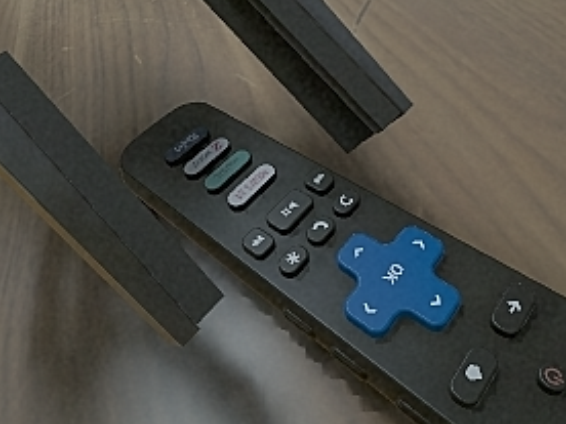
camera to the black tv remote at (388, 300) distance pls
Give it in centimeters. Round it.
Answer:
12
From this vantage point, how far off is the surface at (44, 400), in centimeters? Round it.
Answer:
14
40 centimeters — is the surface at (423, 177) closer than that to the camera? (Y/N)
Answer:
Y
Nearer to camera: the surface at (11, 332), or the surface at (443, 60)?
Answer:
surface at (11, 332)
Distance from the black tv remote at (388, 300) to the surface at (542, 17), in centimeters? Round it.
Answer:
16
